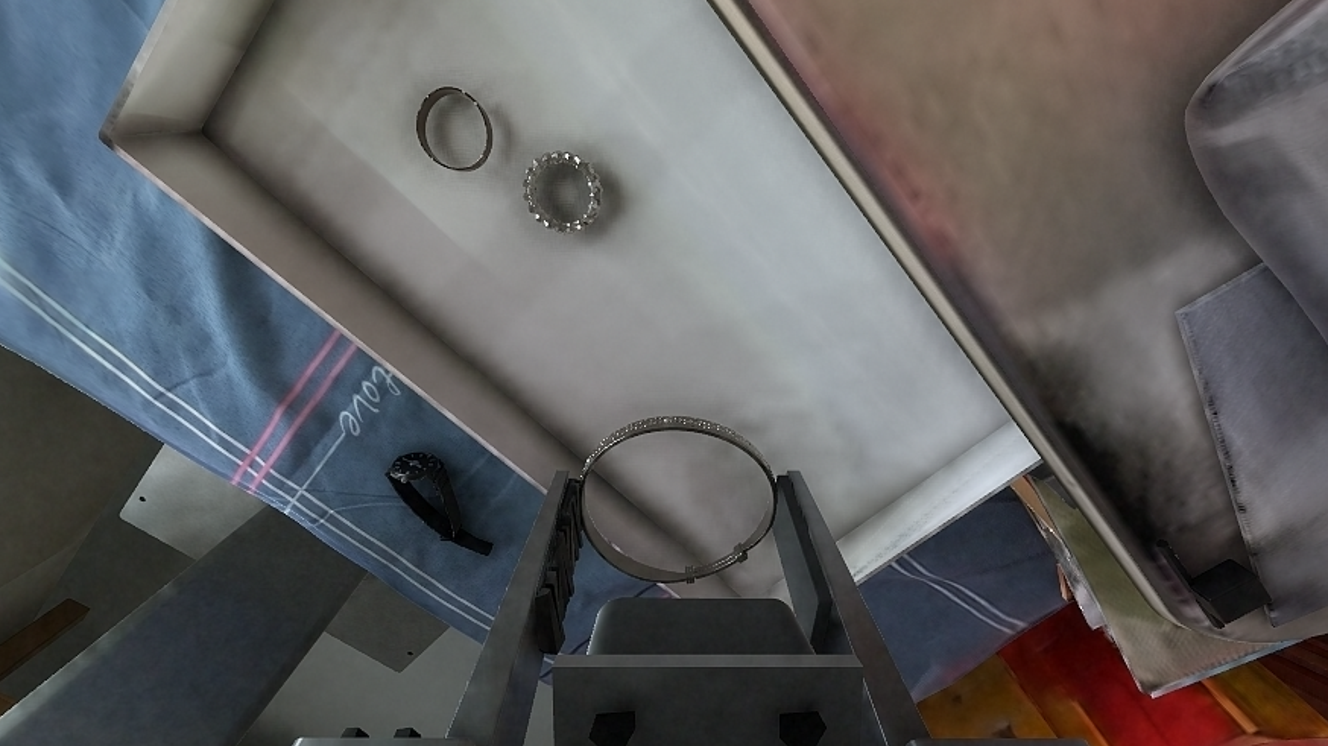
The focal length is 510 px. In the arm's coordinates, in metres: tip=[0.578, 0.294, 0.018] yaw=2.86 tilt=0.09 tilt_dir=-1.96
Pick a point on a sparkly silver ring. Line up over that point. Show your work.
Sparkly silver ring: pixel (538, 167)
Where the gripper would land: (674, 442)
Error right in the picture ≈ -0.038 m
Error up in the picture ≈ 0.090 m
Picture right, in the arm's axes = (cos(yaw), sin(yaw)) = (cos(2.86), sin(2.86)) = (-0.961, 0.278)
Picture up, in the arm's axes = (-sin(yaw), cos(yaw)) = (-0.278, -0.961)
Move = error right × picture right + error up × picture up = -0.038 × (-0.961, 0.278) + 0.090 × (-0.278, -0.961) = (0.011, -0.097) m
Goal = tip + move = (0.578, 0.294) + (0.011, -0.097) = (0.589, 0.197) m
Length of the move = √(0.011² + (-0.097)²) = 0.098 m
Lined up before the move (within 0.02 m)? 0.098 ≥ 0.02, so no
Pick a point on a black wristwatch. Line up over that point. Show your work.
Black wristwatch: pixel (414, 500)
Where the gripper would land: (674, 442)
Error right in the picture ≈ -0.209 m
Error up in the picture ≈ -0.147 m
Picture right, in the arm's axes = (cos(yaw), sin(yaw)) = (cos(2.86), sin(2.86)) = (-0.961, 0.278)
Picture up, in the arm's axes = (-sin(yaw), cos(yaw)) = (-0.278, -0.961)
Move = error right × picture right + error up × picture up = -0.209 × (-0.961, 0.278) + (-0.147) × (-0.278, -0.961) = (0.242, 0.083) m
Goal = tip + move = (0.578, 0.294) + (0.242, 0.083) = (0.820, 0.377) m
Length of the move = √(0.242² + 0.083²) = 0.256 m
Lined up before the move (within 0.02 m)? 0.256 ≥ 0.02, so no
